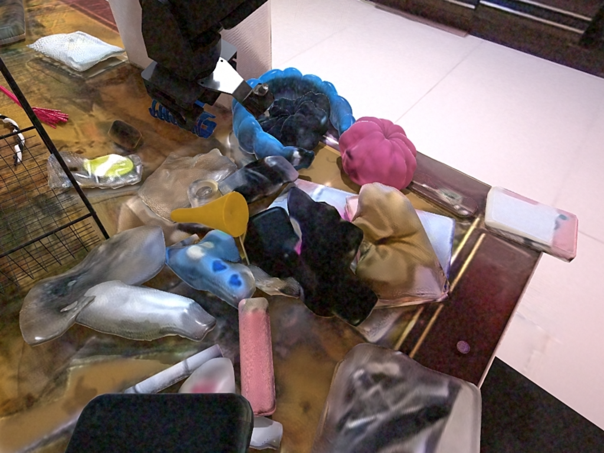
1. Given the pink rectangular bar near (253, 329) and the pink ribbed ball near (386, 144), return the one closer to the camera.
1: the pink rectangular bar 2: the pink ribbed ball
1
2. Not the pixel distance, the real one: how far is the spot at (127, 170) from the white pack near (78, 45)?
1: 21.3 cm 2: 32.5 cm
2
3. Tell me the distance from the viewpoint to the white pack near (78, 45).
1: 29.3 cm 2: 62.3 cm
2
4. How far away from the viewer does the black wire rack near (52, 148) sit?
1: 30.5 cm 2: 17.7 cm 3: 52.6 cm 4: 10.3 cm
1
5. The golden crumpled fabric near (407, 263) or the spot at (255, 348), farther from camera?
1: the golden crumpled fabric near (407, 263) 2: the spot at (255, 348)
1
6. distance camera the spot at (174, 82)
1: 41.2 cm 2: 68.8 cm
1
